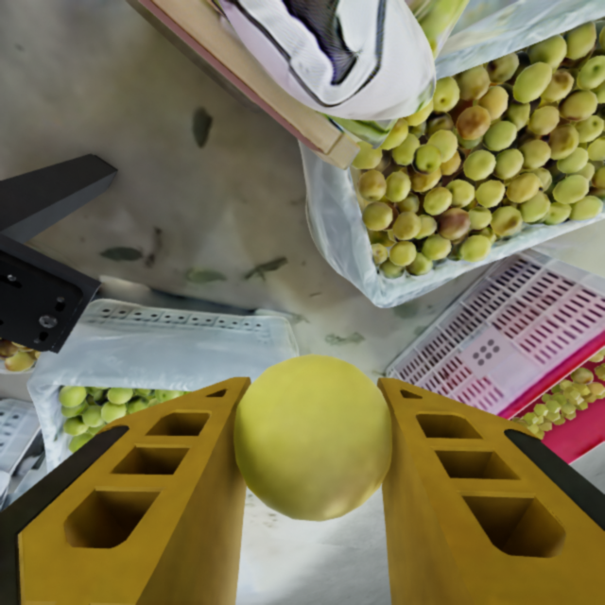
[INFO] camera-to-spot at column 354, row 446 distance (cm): 6.3
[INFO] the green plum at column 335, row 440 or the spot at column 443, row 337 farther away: spot at column 443, row 337
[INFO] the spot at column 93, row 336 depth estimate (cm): 51.9
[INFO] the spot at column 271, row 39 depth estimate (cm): 14.1
